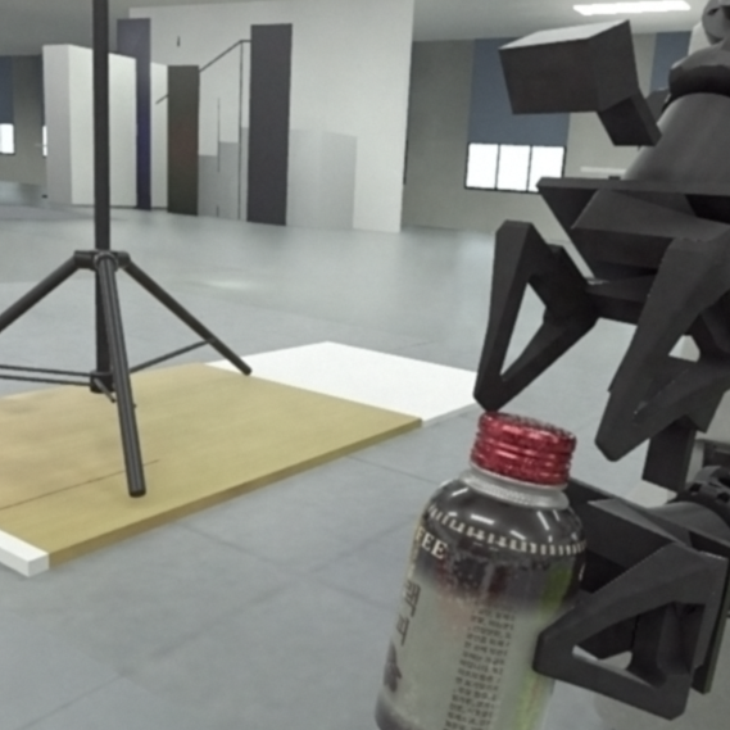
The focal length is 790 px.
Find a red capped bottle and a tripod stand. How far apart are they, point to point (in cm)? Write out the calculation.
Red capped bottle: pixel (445, 676), depth ≈ 27.5 cm
Tripod stand: pixel (114, 359), depth ≈ 126.1 cm
Gap in the image plane ≈ 55.4 cm
Depth gap = 126.1 - 27.5 = 98.6 cm
Straight-line distance = √(gap in the image plane² + depth gap²) = √(55.4² + 98.6²) = 113.1 cm
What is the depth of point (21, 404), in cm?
157.2
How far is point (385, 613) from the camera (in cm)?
94.6
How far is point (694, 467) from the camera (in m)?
0.451
